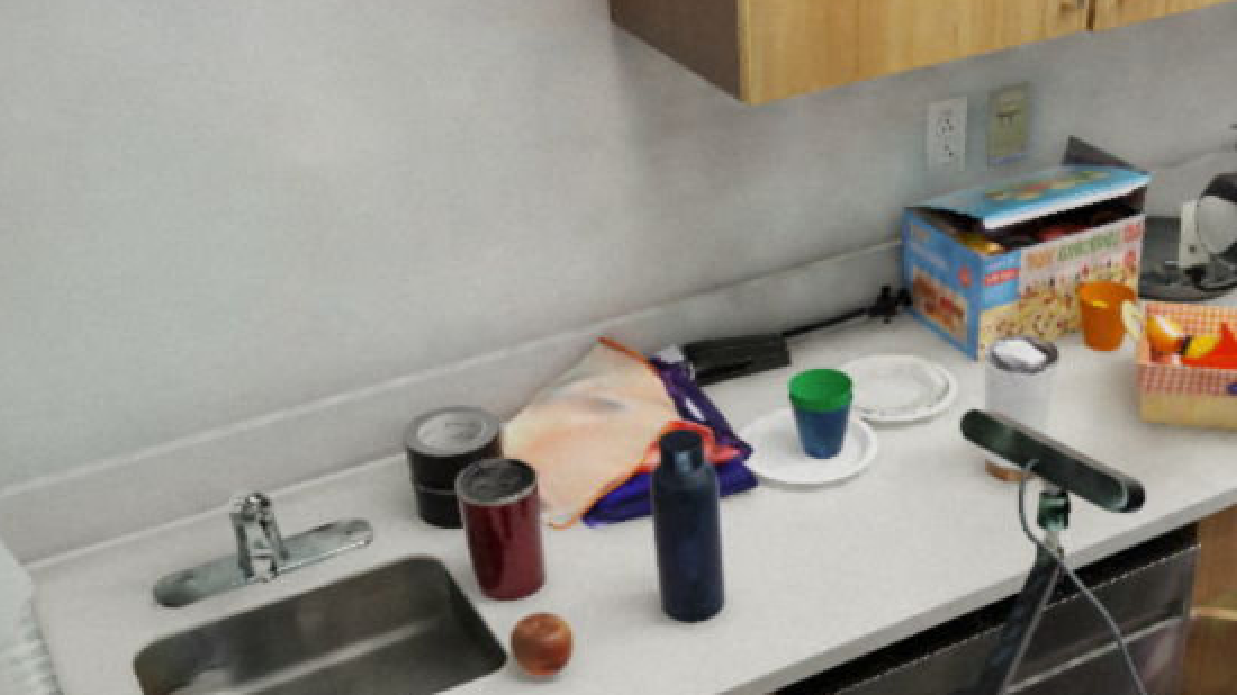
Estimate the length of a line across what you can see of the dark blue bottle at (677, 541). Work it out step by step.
Physical span ≈ 7.1 cm
Opposite edges: (654, 543), (721, 539)
Span in pixels = √((721 − 654)² + (543 − 539)²) = 67 px
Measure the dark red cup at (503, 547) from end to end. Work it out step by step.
Physical span ≈ 15.8 cm
Opposite edges: (493, 459), (509, 600)
Span in pixels = √((509 − 493)² + (600 − 459)²) = 142 px
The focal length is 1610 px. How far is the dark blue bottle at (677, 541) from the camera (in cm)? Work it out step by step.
Distance from the camera = focal length × physical span / span in pixels = 1610 × 7.1 / 67 = 170.6 cm
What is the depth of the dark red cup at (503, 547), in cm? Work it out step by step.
Distance from the camera = focal length × physical span / span in pixels = 1610 × 15.8 / 142 = 179.1 cm
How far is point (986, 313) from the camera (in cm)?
219.5
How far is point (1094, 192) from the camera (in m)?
2.192
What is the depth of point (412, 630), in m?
1.948
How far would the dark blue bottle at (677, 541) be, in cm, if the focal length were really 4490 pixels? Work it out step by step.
Distance from the camera = focal length × physical span / span in pixels = 4490 × 7.1 / 67 = 475.8 cm
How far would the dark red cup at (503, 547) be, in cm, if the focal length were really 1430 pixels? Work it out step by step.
Distance from the camera = focal length × physical span / span in pixels = 1430 × 15.8 / 142 = 159.1 cm
